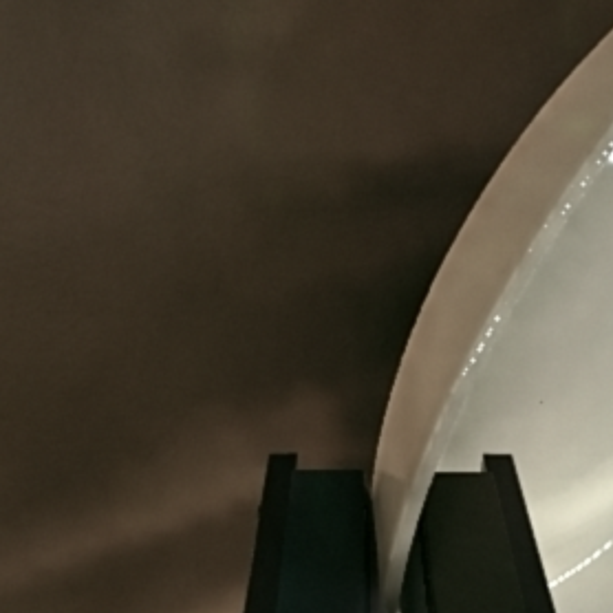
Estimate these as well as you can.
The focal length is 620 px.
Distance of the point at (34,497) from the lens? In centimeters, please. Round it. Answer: The camera sees the point at (34,497) at a depth of 12 cm.
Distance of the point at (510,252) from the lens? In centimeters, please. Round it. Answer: The camera sees the point at (510,252) at a depth of 6 cm.
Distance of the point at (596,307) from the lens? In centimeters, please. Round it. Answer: The camera sees the point at (596,307) at a depth of 12 cm.
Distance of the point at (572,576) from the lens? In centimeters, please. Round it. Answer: The camera sees the point at (572,576) at a depth of 18 cm.
